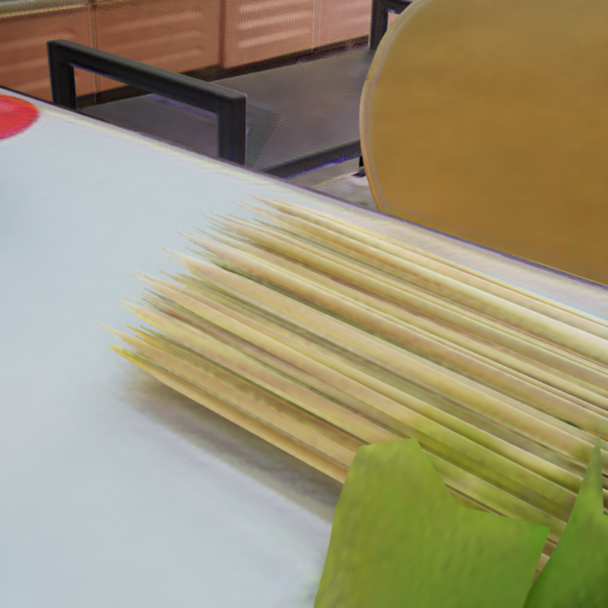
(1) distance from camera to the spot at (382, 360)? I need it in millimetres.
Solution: 181
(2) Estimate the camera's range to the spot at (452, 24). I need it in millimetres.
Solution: 462
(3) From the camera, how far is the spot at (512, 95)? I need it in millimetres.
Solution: 476
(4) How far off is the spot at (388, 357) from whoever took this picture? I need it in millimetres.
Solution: 178
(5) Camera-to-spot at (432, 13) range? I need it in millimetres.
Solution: 460
